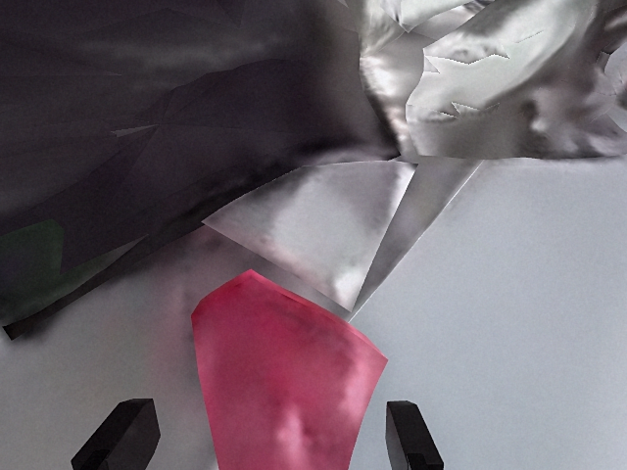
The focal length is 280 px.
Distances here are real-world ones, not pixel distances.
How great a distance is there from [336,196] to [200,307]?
7.9 cm

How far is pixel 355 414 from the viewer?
9.3cm

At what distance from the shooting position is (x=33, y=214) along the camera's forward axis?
0.146 m

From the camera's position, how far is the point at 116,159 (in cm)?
13.5

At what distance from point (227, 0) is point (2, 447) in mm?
159

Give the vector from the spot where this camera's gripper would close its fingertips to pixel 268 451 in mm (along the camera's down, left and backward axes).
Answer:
(13, 1, -4)

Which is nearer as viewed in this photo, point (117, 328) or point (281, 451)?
point (281, 451)

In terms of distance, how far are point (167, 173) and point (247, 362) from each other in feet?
0.331

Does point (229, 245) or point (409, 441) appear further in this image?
point (229, 245)

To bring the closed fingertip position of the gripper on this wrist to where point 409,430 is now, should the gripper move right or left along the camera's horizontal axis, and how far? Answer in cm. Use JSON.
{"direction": "right", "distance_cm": 3.8}

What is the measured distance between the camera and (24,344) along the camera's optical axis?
0.116 meters

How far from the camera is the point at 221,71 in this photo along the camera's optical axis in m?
0.140

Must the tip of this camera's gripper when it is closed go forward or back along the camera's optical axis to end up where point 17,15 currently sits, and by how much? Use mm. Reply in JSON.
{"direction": "back", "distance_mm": 47}

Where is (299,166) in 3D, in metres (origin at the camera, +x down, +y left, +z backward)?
(-0.038, 0.008, -0.158)

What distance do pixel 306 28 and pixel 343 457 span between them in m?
0.160

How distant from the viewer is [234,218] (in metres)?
0.134

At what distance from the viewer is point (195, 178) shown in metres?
0.150

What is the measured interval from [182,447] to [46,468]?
0.045m

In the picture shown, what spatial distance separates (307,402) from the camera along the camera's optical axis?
0.313 ft

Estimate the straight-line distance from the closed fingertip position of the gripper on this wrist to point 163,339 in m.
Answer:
0.059

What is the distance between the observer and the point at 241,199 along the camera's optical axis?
14.1 cm

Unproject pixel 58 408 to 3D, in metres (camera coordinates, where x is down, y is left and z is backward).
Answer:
(0.064, 0.094, -0.104)

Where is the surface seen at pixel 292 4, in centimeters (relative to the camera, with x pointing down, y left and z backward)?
(-7.7, 0.7, -9.4)

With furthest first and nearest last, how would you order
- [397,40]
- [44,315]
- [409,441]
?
[397,40] → [44,315] → [409,441]

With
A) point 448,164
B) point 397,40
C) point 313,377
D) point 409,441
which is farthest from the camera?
point 397,40

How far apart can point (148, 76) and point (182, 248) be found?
0.075 meters

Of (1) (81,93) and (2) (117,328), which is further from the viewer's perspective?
(2) (117,328)
